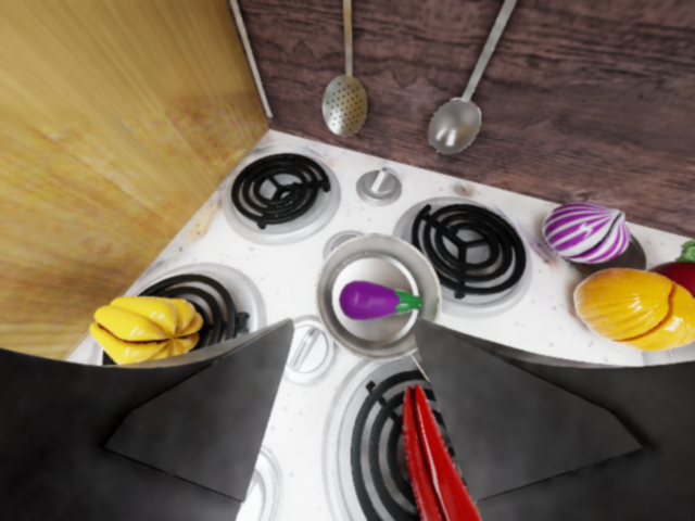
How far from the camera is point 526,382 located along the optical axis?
4.9 cm

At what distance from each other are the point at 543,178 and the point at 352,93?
0.744ft

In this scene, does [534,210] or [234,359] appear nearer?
[234,359]

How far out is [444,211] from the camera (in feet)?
0.703

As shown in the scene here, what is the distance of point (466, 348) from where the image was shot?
7.2 centimetres

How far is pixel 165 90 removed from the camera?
0.582ft

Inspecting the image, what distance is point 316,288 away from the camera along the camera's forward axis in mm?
159

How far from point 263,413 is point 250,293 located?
0.401 ft

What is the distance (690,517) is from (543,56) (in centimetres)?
24.8

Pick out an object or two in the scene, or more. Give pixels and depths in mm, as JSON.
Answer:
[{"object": "purple eggplant", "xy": [378, 300], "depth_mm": 157}, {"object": "silver ladle", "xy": [449, 118], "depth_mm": 207}, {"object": "hanging utensil", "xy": [237, 10], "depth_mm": 193}, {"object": "yellow bell pepper", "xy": [161, 319], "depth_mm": 129}, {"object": "silver slotted skimmer", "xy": [342, 112], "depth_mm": 236}, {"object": "orange pumpkin", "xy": [611, 303], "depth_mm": 154}]

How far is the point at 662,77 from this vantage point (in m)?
0.143

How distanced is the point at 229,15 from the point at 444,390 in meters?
0.357

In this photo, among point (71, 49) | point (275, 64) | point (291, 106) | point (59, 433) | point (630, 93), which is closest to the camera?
point (59, 433)

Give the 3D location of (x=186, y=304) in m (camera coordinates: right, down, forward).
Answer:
(-0.113, 0.031, 0.145)

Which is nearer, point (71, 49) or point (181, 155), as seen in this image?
point (71, 49)

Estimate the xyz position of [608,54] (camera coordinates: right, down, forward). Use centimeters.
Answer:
(18.1, -14.3, 14.4)

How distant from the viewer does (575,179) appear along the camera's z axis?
21.5 cm

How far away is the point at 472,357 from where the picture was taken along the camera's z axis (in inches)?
2.70
